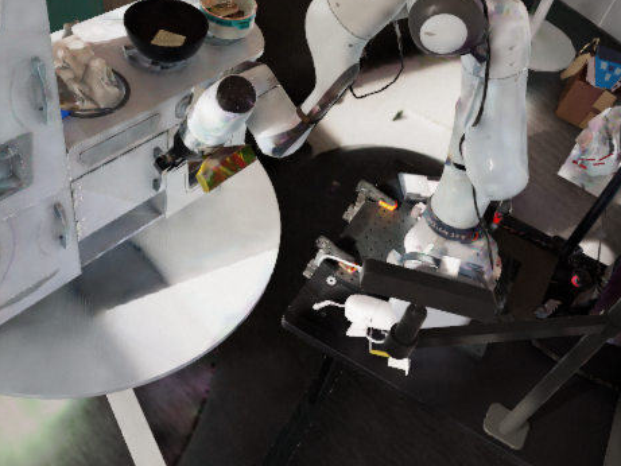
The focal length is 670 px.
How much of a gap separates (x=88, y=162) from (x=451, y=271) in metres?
0.75

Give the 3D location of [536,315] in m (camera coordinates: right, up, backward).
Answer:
(0.508, -0.186, -1.493)

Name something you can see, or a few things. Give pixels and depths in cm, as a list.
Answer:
- black bowl (142, 30): 140.6 cm
- white rounded gadget (385, 318): 137.6 cm
- sink basin (127, 89): 133.7 cm

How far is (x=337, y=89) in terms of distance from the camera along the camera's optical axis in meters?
1.12

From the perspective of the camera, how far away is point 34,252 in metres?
1.33

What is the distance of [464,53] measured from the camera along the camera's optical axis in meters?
1.02

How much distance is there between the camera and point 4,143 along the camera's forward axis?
1.09 metres

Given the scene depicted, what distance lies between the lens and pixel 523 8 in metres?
1.02

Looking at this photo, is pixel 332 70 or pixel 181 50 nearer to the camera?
pixel 332 70

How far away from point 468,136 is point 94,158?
70.6 cm

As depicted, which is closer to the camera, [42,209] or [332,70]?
[332,70]

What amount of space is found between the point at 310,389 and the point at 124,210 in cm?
99.3

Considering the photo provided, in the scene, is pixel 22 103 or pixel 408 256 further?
pixel 408 256

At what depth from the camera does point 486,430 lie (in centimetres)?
129.4

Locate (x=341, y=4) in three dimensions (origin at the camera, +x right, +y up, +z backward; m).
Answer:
(0.048, 0.351, -1.017)

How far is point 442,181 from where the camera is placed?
1.33 meters

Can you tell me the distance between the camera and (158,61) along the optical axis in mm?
1349

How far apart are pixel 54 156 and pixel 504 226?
104.6 cm
